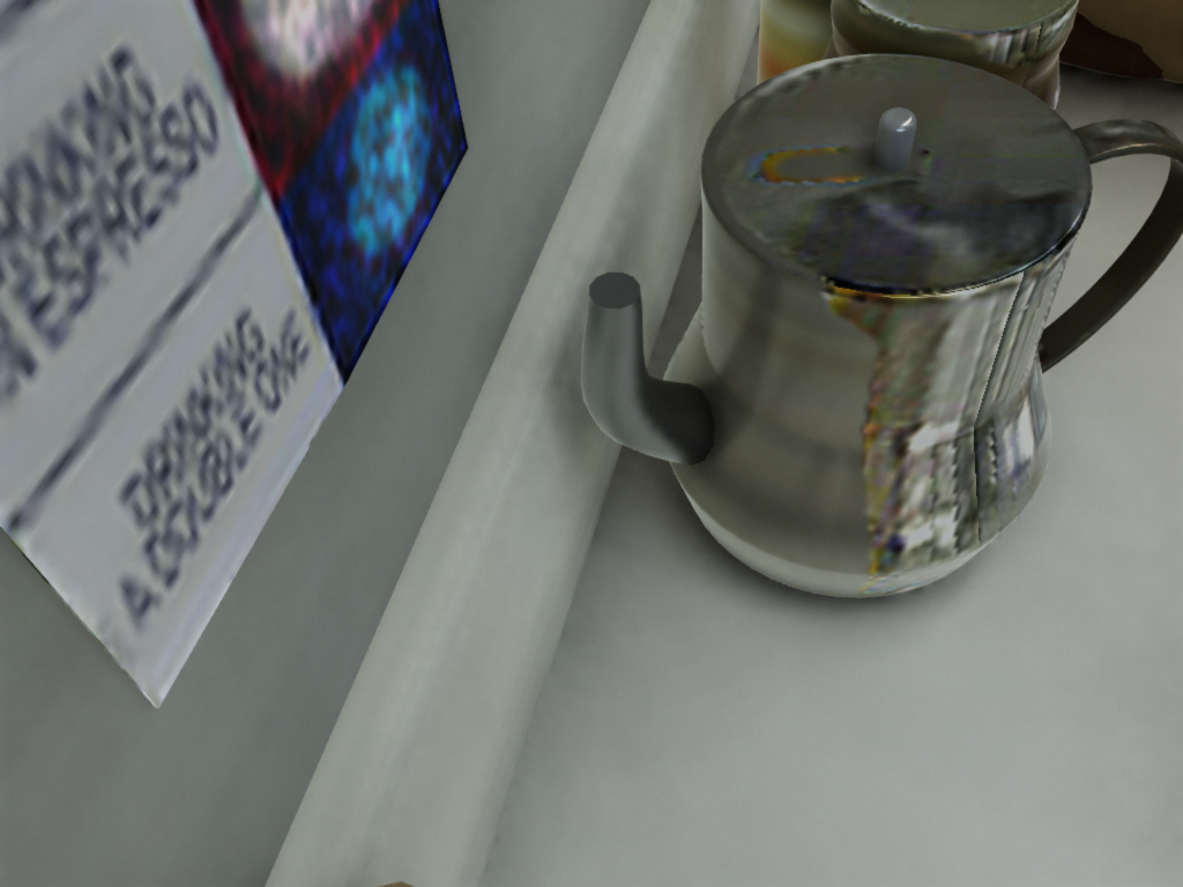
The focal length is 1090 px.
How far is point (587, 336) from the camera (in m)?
0.257
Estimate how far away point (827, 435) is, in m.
0.281
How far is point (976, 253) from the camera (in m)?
0.243
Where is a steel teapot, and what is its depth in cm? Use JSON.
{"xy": [848, 319], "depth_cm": 24.7}
